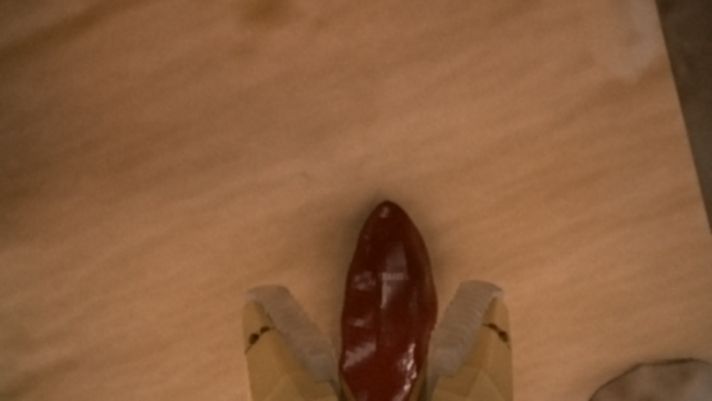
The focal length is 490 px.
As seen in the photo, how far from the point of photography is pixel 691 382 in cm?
26.6

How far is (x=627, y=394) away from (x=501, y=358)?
17.6 cm

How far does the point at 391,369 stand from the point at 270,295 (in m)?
0.091

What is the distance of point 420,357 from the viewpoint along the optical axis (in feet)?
0.799

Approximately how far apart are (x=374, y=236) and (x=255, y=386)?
109 mm

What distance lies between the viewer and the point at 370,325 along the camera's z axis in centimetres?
23.7

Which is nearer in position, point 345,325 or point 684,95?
point 345,325

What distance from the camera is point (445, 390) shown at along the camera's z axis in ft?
0.395

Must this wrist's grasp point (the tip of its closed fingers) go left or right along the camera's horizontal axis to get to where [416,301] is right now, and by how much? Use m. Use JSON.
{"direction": "right", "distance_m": 0.022}

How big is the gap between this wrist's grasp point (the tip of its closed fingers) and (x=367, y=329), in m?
0.038

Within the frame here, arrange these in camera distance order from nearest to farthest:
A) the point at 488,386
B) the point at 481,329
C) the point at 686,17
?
the point at 488,386 → the point at 481,329 → the point at 686,17

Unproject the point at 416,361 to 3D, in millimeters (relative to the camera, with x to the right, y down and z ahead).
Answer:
(30, 79, 242)

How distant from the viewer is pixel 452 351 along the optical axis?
0.128m

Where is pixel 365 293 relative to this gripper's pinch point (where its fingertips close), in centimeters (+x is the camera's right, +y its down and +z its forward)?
(-0.3, 0.5, 2.9)

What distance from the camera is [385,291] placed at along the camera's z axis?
232 mm

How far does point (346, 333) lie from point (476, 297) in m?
0.090

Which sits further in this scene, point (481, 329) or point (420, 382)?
point (481, 329)

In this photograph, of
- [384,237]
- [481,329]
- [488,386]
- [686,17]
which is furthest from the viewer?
[686,17]

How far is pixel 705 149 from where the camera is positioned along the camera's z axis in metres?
0.682

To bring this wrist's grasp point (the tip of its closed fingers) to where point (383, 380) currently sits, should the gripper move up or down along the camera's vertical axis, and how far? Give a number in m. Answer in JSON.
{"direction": "down", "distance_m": 0.049}

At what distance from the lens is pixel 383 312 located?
9.21 inches

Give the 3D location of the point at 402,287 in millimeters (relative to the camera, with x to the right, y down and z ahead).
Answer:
(22, 41, 232)

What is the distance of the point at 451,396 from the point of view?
119mm

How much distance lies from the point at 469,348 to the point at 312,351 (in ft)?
0.143

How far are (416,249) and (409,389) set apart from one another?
0.233 ft

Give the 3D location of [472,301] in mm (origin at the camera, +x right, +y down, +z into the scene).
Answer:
(40, 35, 168)

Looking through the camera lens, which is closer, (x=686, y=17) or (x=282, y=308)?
(x=282, y=308)
